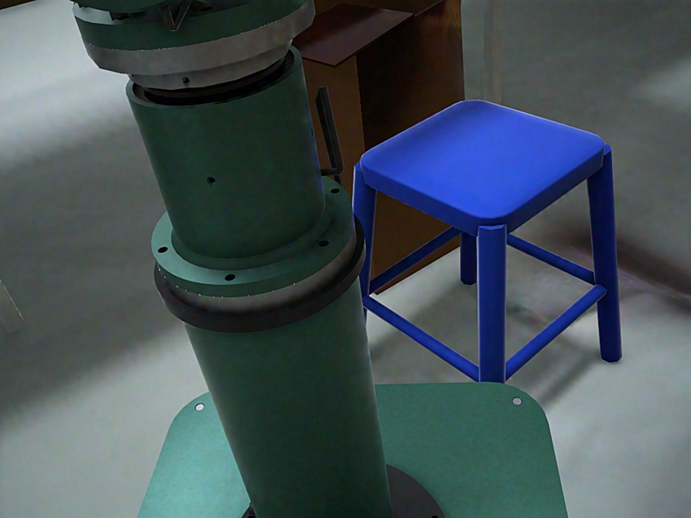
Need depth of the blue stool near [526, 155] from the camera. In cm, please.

91.7

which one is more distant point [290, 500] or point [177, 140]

point [290, 500]

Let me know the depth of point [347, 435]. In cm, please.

49.2

